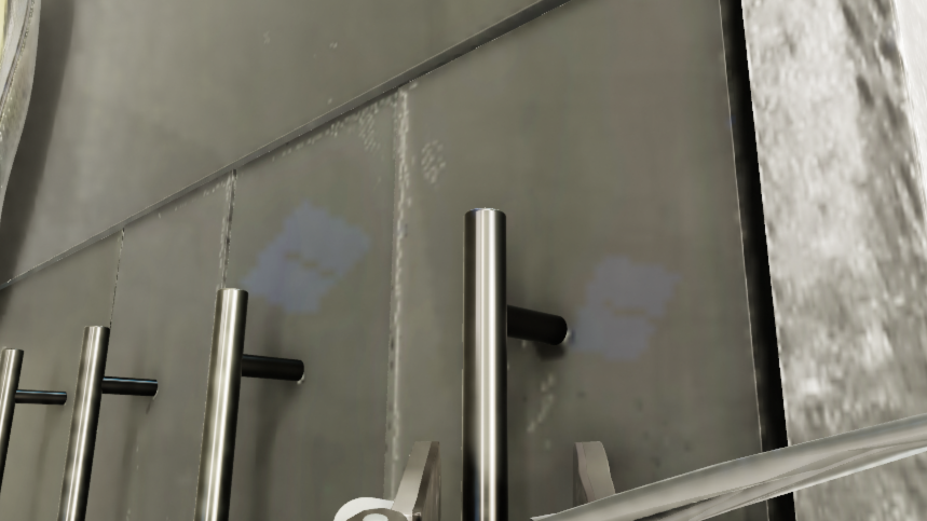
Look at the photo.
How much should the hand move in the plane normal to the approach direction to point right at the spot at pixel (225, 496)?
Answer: Left 0.105 m, down 0.045 m.
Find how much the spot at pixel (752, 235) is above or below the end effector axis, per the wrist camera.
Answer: Up 0.061 m.
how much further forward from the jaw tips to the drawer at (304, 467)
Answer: 0.099 m.
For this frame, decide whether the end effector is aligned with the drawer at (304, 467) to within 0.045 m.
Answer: No.
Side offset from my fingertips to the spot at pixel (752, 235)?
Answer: Right 0.063 m.
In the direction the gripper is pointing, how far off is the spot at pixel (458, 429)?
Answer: 0.051 m.
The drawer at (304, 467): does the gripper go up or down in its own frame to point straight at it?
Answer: Down.
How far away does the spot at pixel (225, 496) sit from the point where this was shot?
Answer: 0.273 m.
